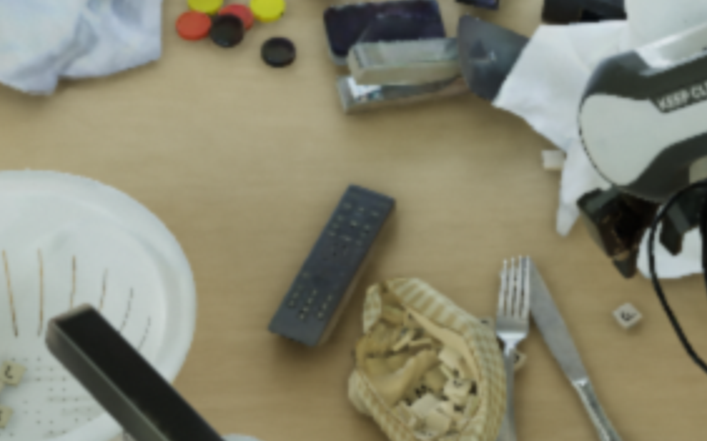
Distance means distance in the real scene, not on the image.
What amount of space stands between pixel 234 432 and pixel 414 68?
1.255ft

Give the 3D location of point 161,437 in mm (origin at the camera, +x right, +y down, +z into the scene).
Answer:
(-118, 134, 1338)

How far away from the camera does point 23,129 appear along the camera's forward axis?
6.265 ft

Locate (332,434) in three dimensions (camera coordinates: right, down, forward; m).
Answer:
(-0.017, 0.171, 1.730)

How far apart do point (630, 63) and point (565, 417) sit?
44.1 cm

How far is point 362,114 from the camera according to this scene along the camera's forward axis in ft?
6.340

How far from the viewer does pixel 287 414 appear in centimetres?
174.0

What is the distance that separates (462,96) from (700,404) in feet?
1.219

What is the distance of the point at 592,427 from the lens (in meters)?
1.742

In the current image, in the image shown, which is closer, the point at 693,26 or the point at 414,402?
the point at 693,26

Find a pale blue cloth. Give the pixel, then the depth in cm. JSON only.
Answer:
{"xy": [114, 3], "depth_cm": 198.1}

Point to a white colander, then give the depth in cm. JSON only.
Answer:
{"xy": [161, 329], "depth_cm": 165.3}

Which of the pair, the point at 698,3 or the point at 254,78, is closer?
the point at 698,3

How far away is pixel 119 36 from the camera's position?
194.6cm

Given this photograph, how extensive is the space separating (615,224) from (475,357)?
0.155 m

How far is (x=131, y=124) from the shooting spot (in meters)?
1.917

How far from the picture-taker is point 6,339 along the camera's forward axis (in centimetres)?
174.8

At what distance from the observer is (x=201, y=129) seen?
6.286ft

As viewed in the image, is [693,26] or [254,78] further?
[254,78]
